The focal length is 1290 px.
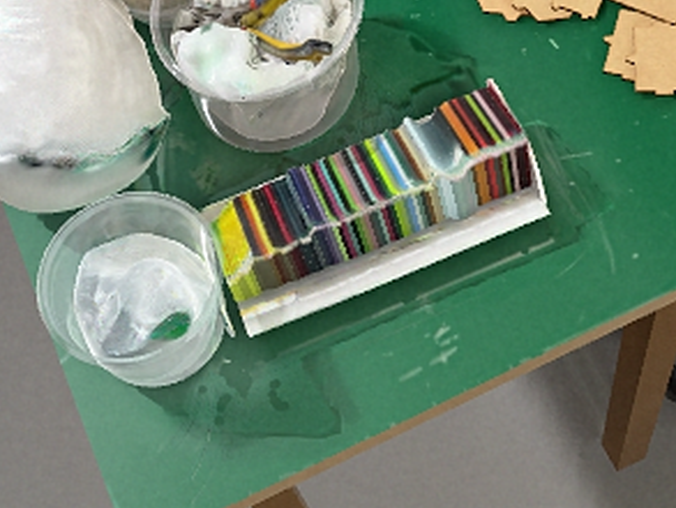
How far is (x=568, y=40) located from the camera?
922mm

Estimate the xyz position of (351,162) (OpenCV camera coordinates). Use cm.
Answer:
(0.9, -6.0, 84.9)

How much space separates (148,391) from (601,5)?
42.2 centimetres

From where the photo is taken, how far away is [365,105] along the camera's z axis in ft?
3.021

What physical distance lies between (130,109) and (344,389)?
227 millimetres

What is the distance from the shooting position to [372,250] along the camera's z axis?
0.850 metres

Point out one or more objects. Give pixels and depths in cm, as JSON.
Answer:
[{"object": "clear round tub", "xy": [259, 125], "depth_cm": 87.6}]

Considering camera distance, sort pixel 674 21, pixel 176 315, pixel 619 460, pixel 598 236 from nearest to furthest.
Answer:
pixel 176 315
pixel 598 236
pixel 674 21
pixel 619 460

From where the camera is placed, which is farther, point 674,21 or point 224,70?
point 674,21

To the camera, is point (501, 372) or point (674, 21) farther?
point (674, 21)

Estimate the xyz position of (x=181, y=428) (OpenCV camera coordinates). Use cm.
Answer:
(-10.2, 11.3, 83.4)

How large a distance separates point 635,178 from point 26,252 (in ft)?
1.391

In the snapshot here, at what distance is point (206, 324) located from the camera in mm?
806

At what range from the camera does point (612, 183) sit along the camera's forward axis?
87.0 centimetres

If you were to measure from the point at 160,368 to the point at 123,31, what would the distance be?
0.225 metres

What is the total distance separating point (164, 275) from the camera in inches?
30.94

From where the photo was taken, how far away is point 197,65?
0.813 m

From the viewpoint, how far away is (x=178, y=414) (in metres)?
0.838
